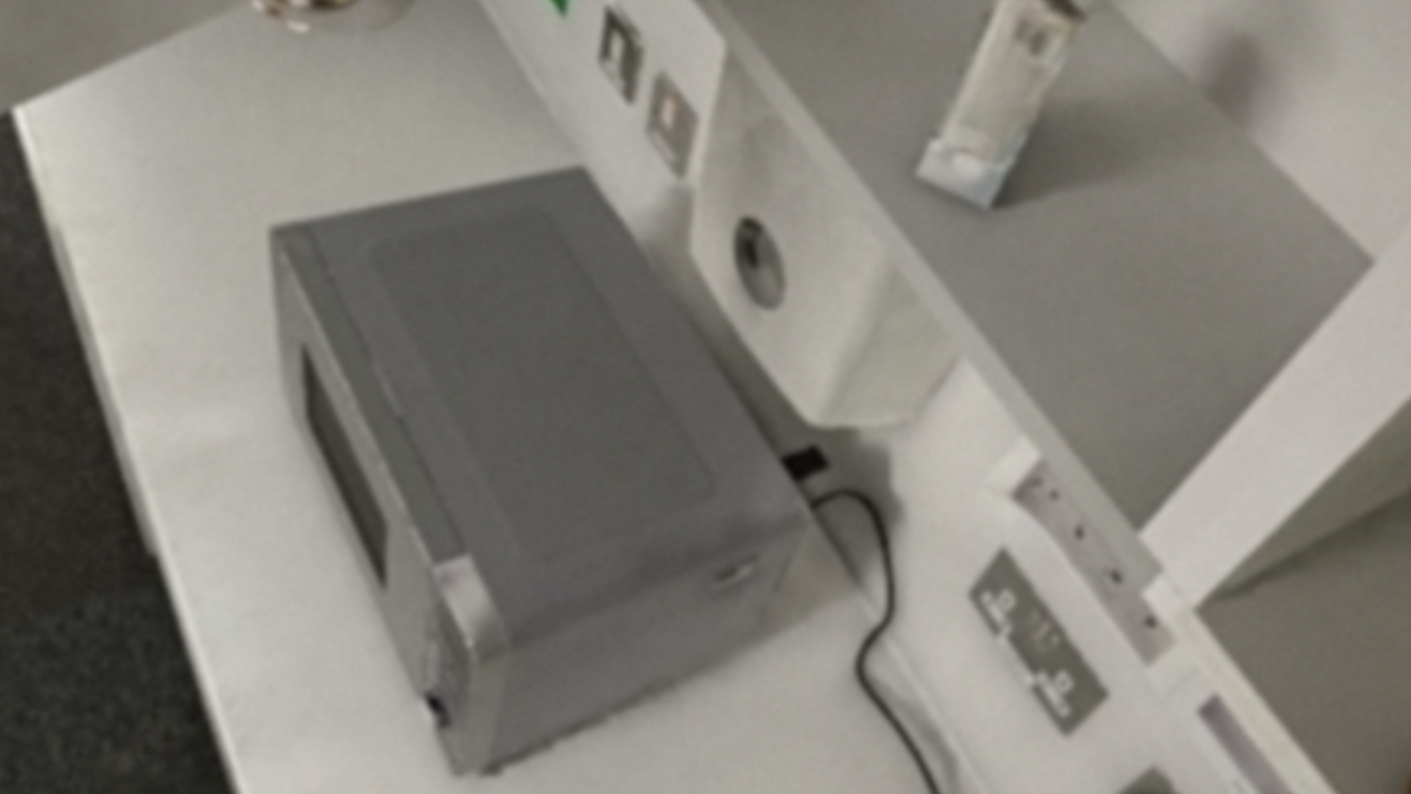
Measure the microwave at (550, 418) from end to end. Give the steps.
Real size ~ 47.5 cm
Endpoints: (451, 192), (665, 679)
Apparent size = sqrt((665 - 451)**2 + (679 - 192)**2) = 532 px
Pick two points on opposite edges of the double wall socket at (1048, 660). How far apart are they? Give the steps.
Real size ~ 14.7 cm
Endpoints: (985, 568), (1089, 719)
Apparent size = sqrt((1089 - 985)**2 + (719 - 568)**2) = 183 px
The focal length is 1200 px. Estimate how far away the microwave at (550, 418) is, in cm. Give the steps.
Distance from the camera = focal length * real size / apparent size = 1200 * 47.5 / 532 = 107.1 cm
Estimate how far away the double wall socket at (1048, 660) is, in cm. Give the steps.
Distance from the camera = focal length * real size / apparent size = 1200 * 14.7 / 183 = 96.4 cm
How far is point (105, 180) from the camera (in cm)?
131.6
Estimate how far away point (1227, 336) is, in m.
0.58
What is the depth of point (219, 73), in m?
1.46
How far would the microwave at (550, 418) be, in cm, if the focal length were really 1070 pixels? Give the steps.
Distance from the camera = focal length * real size / apparent size = 1070 * 47.5 / 532 = 95.5 cm
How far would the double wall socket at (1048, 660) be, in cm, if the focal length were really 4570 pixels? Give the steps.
Distance from the camera = focal length * real size / apparent size = 4570 * 14.7 / 183 = 367.1 cm
